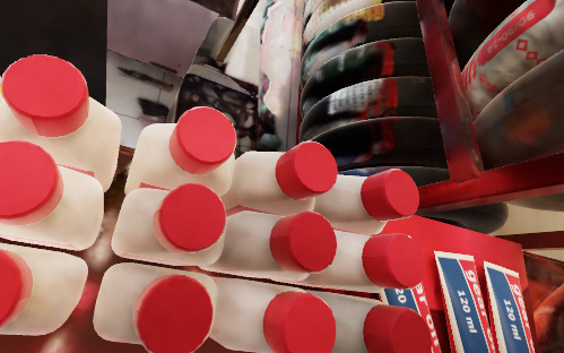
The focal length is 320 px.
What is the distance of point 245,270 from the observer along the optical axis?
18.2cm

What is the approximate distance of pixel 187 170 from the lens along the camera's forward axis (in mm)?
156

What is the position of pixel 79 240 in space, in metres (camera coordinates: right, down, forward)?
(-0.101, 0.032, 0.148)

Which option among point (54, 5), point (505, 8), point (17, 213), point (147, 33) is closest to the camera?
point (17, 213)

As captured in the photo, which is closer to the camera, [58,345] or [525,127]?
[58,345]

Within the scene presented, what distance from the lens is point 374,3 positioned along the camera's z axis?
81.0cm

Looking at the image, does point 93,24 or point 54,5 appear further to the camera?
point 93,24

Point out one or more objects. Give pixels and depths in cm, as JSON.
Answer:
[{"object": "white red bottle", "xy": [46, 289], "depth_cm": 12.5}, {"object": "red tire rack", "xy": [460, 189], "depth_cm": 43.0}]

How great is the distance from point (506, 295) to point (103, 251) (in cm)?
37.2

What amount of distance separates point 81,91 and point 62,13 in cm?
27.8

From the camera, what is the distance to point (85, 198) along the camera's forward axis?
0.476 ft

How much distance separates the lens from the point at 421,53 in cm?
71.9

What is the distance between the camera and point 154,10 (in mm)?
1069

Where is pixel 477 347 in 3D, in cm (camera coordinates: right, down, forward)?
(16.2, 14.3, 28.8)

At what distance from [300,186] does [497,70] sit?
1.200ft

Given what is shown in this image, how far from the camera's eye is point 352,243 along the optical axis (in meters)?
0.204

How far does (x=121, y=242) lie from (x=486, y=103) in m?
0.478

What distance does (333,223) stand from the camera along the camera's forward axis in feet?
0.727
